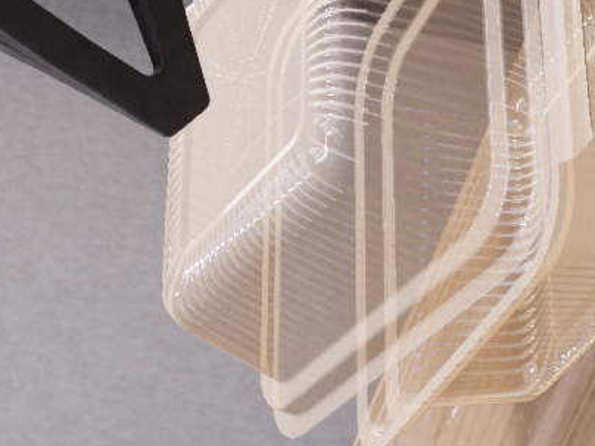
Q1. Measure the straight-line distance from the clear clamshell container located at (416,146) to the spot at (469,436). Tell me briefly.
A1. My estimate is 161 mm.

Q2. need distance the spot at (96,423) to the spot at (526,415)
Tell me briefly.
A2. Looks like 1557 mm.

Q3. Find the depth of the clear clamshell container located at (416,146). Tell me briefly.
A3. The camera is 432 mm from the clear clamshell container located at (416,146).

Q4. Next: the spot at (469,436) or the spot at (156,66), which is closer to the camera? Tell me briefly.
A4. Looks like the spot at (156,66).

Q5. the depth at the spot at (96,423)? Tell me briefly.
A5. About 2061 mm.

